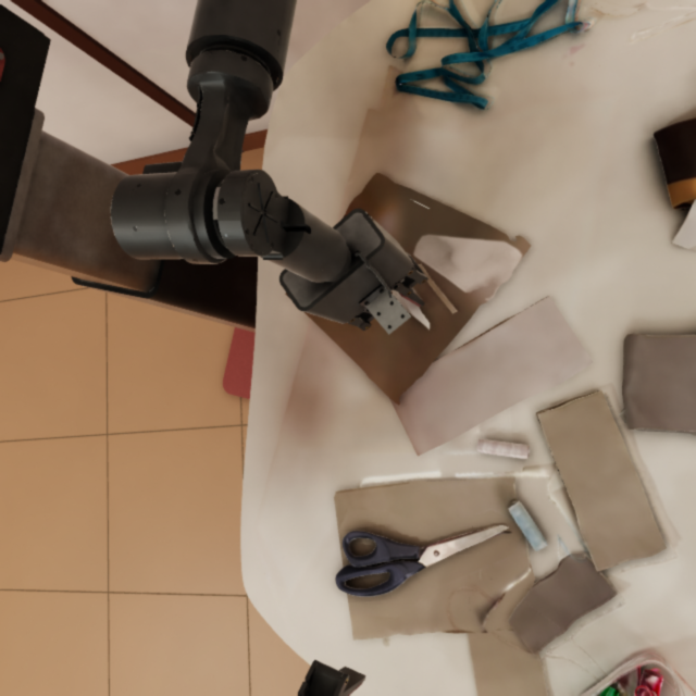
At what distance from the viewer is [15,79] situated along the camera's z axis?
743 mm

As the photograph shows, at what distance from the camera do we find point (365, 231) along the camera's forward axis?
0.62 m

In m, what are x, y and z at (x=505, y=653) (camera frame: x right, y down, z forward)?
(0.167, 0.324, 0.782)

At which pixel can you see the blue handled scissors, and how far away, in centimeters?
(389, 548), 82.8 centimeters

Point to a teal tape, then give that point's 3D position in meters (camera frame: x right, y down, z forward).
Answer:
[480,102], at (0.152, -0.283, 0.849)

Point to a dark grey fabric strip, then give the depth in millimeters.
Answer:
(546, 598), 770 millimeters

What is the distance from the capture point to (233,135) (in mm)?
524

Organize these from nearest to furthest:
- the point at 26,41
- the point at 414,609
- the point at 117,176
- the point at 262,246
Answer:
the point at 262,246
the point at 26,41
the point at 414,609
the point at 117,176

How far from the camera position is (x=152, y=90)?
5.095 ft

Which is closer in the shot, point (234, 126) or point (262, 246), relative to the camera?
point (262, 246)

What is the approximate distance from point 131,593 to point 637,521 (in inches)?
58.18

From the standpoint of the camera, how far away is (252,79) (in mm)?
509

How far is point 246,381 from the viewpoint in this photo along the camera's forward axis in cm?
179.3

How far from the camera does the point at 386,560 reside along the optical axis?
2.719ft

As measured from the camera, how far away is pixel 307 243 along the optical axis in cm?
52.9

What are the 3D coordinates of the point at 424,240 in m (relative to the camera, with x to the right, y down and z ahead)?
(0.090, -0.126, 0.863)

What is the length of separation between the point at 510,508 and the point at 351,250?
0.35 meters

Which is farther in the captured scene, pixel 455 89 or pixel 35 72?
pixel 455 89

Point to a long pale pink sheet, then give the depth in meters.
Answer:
(449, 398), 0.834 meters

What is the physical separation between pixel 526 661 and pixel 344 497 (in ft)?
0.86

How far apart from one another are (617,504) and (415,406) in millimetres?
237
